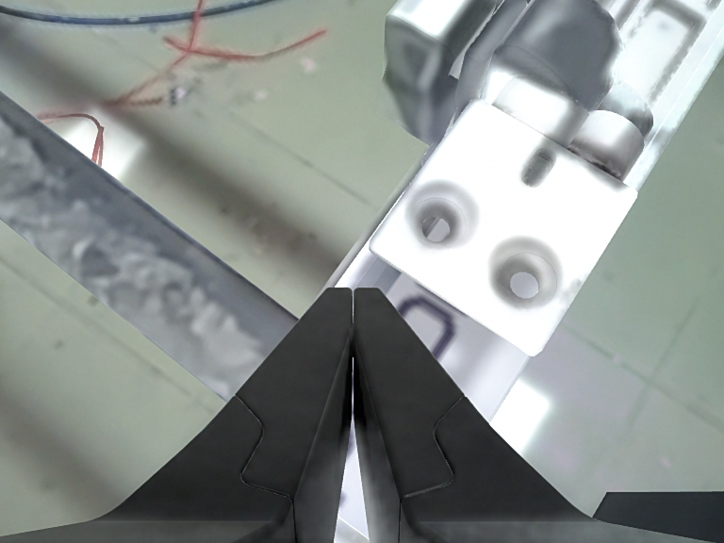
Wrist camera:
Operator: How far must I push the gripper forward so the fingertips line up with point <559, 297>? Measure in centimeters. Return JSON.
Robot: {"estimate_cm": 2.1}
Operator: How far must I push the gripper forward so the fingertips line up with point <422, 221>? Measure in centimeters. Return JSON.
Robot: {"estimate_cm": 3.6}
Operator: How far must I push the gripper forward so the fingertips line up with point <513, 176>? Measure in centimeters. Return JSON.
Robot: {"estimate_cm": 4.1}
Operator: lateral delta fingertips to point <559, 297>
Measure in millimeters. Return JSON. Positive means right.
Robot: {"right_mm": 40}
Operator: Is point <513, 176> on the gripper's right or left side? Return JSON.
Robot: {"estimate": "right"}
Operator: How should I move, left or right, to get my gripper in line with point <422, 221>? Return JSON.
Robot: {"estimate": "right"}
